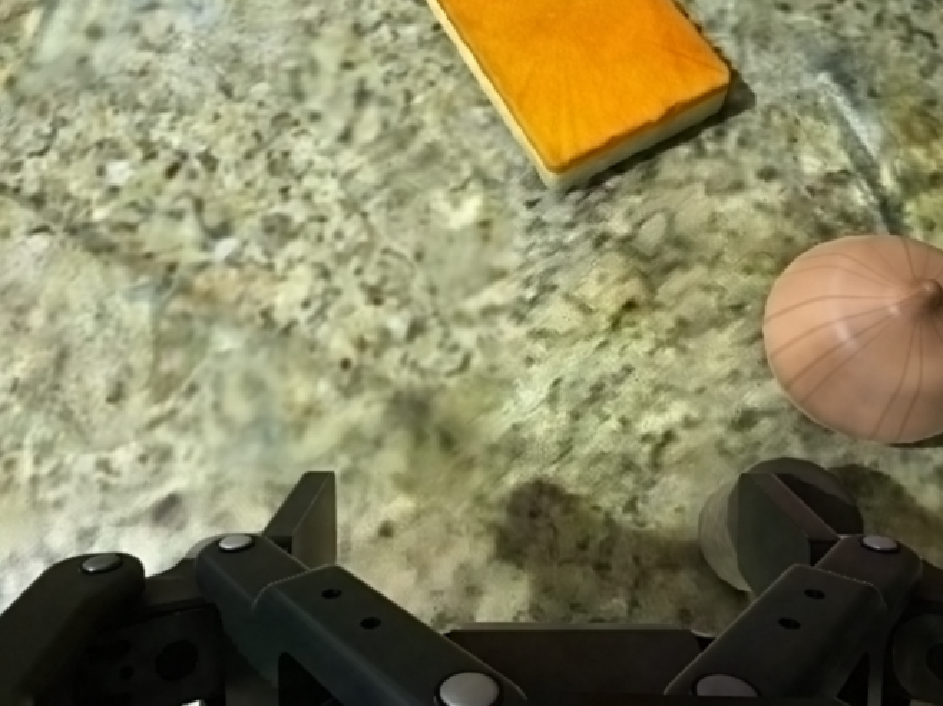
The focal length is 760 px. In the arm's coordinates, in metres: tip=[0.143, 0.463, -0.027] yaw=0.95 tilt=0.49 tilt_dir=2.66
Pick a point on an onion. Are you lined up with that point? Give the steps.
Onion: at (877, 353)
Going straight down, the gripper lands at: (538, 514)
Gap right in the picture ~ 0.083 m
Gap up in the picture ~ 0.032 m
Picture right, in the arm's axes = (cos(yaw), sin(yaw)) = (cos(0.95), sin(0.95)) = (0.582, 0.813)
Picture up, in the arm's axes = (-sin(yaw), cos(yaw)) = (-0.813, 0.582)
Move = gap right * picture right + gap up * picture up = 0.083 * (0.582, 0.813) + 0.032 * (-0.813, 0.582) = (0.022, 0.086) m
New position = tip + move = (0.143, 0.463) + (0.022, 0.086) = (0.165, 0.549) m
Distance to move = sqrt(0.022**2 + 0.086**2) = 0.089 m
Lined up (within 0.02 m)? 0.089 >= 0.02, so no
